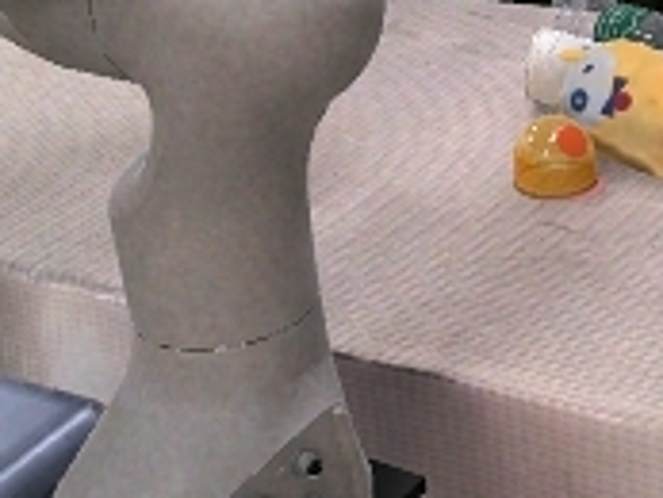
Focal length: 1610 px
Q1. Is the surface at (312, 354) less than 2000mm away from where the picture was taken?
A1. yes

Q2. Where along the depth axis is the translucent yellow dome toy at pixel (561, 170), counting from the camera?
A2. 1328mm

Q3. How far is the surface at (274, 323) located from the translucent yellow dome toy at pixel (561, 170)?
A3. 491mm

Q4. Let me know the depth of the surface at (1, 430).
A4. 1073mm

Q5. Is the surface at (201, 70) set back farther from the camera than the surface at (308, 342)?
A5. no

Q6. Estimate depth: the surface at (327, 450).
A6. 941mm

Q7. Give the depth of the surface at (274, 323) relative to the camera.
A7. 904mm

